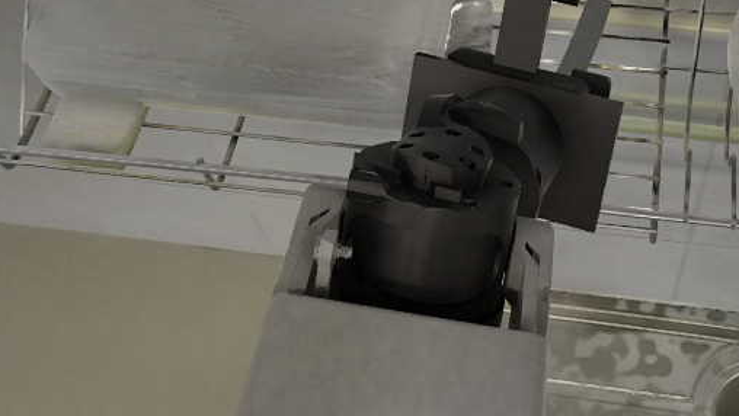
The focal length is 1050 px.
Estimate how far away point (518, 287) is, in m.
0.371
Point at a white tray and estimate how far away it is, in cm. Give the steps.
Position in the image: (344, 51)
Opposite edges: (38, 9), (443, 51)
Size in pixels = √((443 - 38)² + (51 - 9)²) = 407 px
Actual size ≈ 26.8 cm
Distance = focal length · actual size / size in pixels = 1050 · 26.8 / 407 = 69.1 cm
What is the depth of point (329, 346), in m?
0.319
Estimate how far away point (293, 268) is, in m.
0.349
